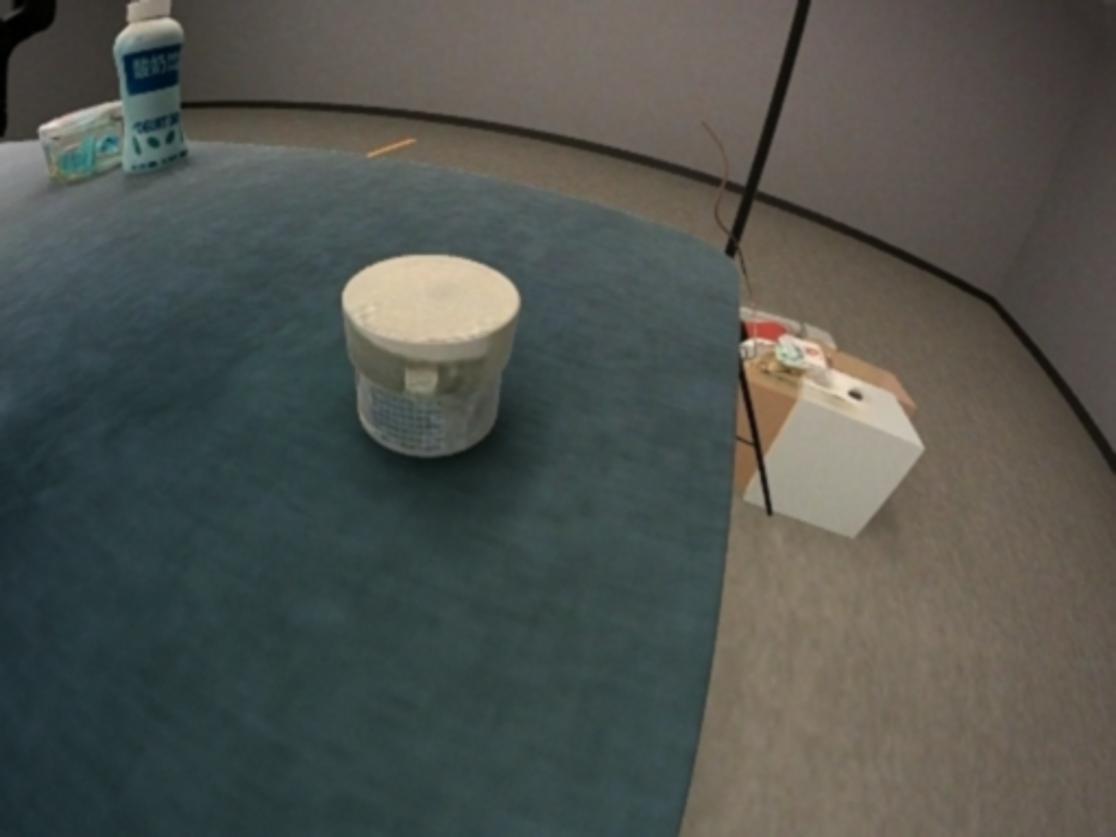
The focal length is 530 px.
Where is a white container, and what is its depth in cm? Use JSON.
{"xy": [404, 434], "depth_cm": 15.9}
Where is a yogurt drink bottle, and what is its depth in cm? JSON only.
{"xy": [166, 142], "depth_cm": 34.2}
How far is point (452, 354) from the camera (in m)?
0.139
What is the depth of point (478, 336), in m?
0.140
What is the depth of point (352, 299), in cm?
14.3
